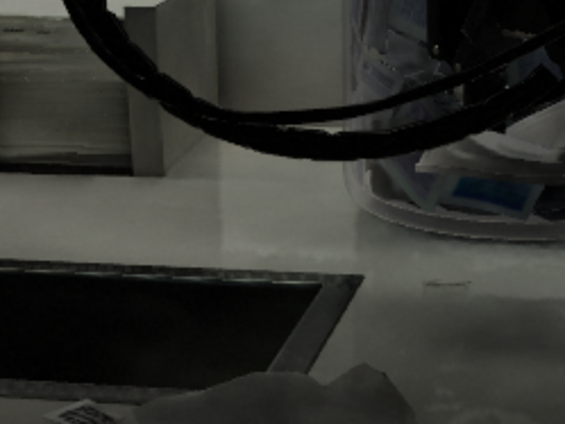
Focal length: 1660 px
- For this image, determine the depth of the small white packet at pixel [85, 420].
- 67.9 cm.
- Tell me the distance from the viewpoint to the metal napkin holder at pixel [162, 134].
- 106.9 cm.
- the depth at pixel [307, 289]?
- 85.3 cm.
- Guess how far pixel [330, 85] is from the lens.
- 120.8 cm.
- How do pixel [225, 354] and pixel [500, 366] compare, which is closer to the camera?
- Pixel [500, 366].
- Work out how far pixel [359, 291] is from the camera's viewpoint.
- 84.2 cm.
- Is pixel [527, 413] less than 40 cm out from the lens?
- Nope.
